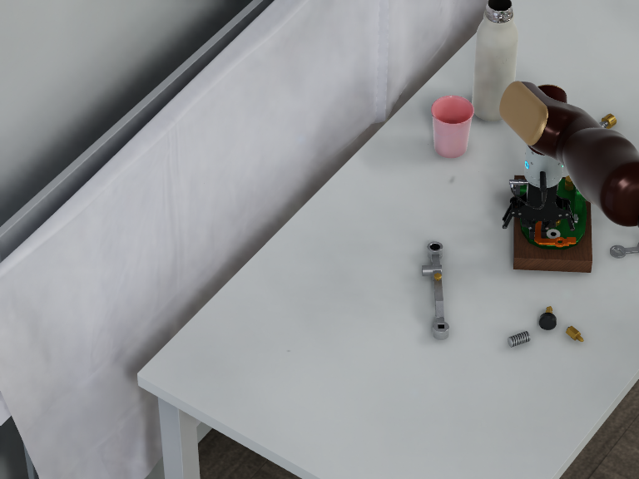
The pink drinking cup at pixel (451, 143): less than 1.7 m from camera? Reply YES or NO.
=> NO
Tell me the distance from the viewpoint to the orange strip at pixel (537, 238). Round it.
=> roughly 3.4 m
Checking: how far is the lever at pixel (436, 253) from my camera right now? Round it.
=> roughly 3.4 m
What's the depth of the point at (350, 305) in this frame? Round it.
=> roughly 3.4 m
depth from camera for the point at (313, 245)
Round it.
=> roughly 3.5 m
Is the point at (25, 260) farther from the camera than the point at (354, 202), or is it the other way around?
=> the point at (354, 202)
